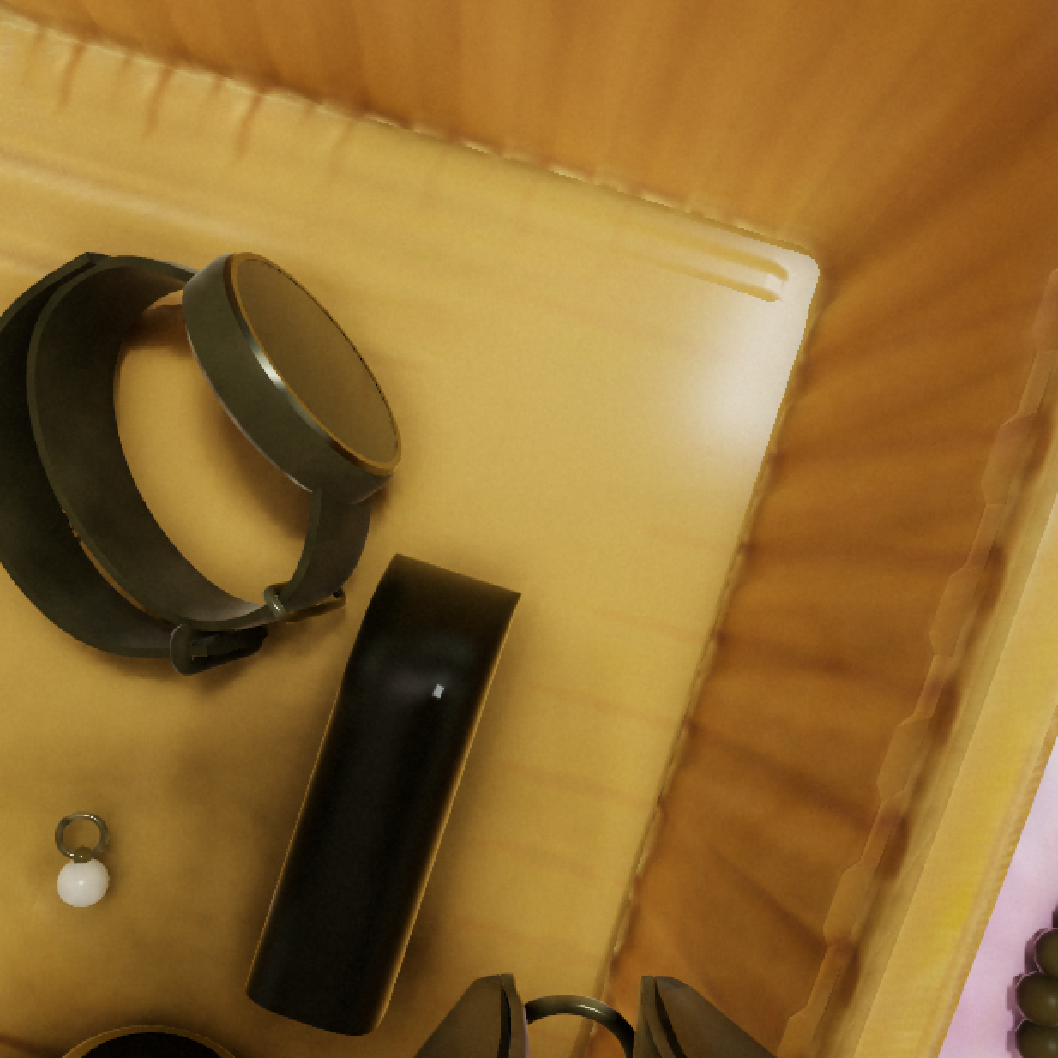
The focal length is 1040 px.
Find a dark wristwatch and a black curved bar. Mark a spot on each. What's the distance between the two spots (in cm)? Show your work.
Dark wristwatch: pixel (40, 426), depth ≈ 15.8 cm
Black curved bar: pixel (381, 842), depth ≈ 15.4 cm
Offset in the image plane ≈ 8.1 cm
Depth offset = 15.8 - 15.4 = 0.4 cm
Distance = sqrt(offset in the image plane^2 + depth offset^2) = sqrt(8.1^2 + 0.4^2) = 8.1 cm
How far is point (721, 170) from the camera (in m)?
0.163
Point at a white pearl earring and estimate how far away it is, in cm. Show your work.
Pixel: (83, 883)
Edges: (80, 811), (83, 906)
Size in the image = sqrt((83 - 80)^2 + (906 - 811)^2) = 95 px
True size ≈ 1.6 cm
Depth = focal length * true size / size in the image = 1040 * 1.6 / 95 = 17.5 cm
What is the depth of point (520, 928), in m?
0.177
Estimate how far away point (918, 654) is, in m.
0.120
